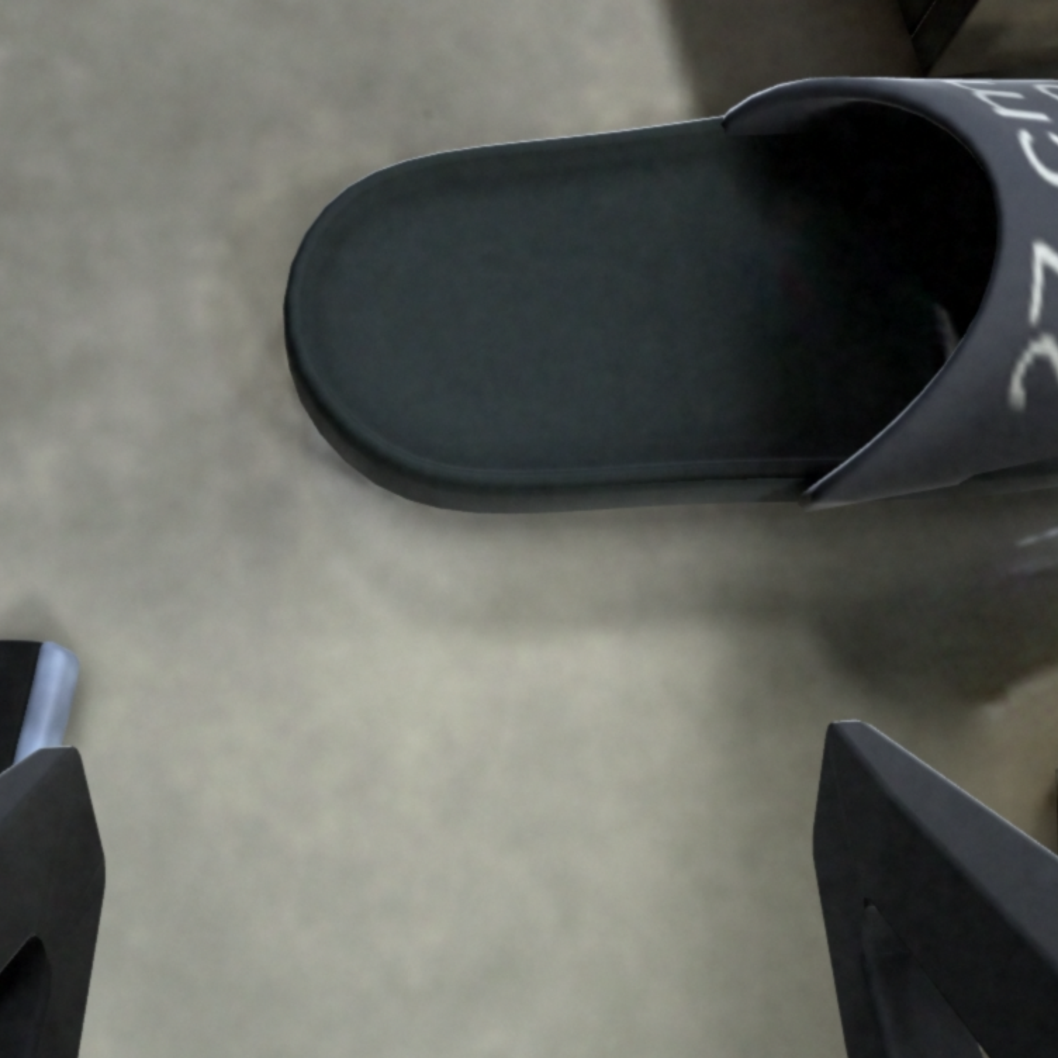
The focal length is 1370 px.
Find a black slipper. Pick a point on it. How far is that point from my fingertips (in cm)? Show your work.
Where the fingertips would meet: at (460, 794), depth ≈ 11.1 cm
Black slipper: at (736, 366), depth ≈ 32.0 cm
Forward = object depth − fingertip depth = 32.0 − 11.1 = 20.9 cm
Right of the fingertips ≈ 5.1 cm
Down from the fingertips ≈ -6.1 cm
Total distance = √(forward² + right² + down²) = √(20.9² + 5.1² + (-6.1)²) = 22.4 cm
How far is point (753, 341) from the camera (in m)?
0.32
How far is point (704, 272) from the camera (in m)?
0.33
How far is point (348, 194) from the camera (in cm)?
30.9
